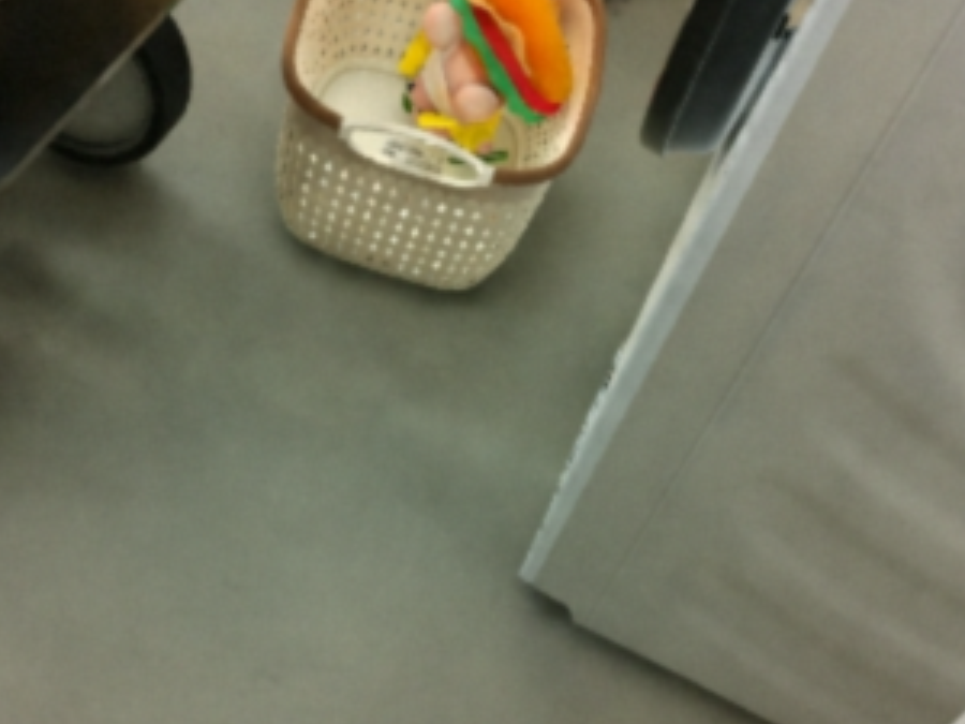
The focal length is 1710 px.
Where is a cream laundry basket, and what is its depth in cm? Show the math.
Position in the image: (336, 120)
Opposite edges: (283, 39), (584, 140)
Apparent size = √((584 − 283)² + (140 − 39)²) = 317 px
Actual size ≈ 23.1 cm
Depth = focal length × actual size / apparent size = 1710 × 23.1 / 317 = 124.6 cm
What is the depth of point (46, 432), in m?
1.164
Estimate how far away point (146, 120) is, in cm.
126.7
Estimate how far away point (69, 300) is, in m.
1.244
